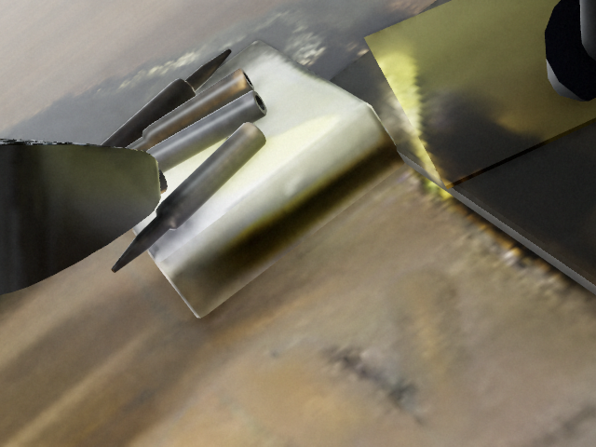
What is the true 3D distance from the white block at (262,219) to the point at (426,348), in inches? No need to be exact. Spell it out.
Three inches
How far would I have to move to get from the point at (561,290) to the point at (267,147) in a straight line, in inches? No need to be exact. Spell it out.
Four inches
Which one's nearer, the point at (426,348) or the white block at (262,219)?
The point at (426,348)
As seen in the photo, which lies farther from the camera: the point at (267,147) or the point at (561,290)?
The point at (267,147)
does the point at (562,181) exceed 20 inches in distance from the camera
No
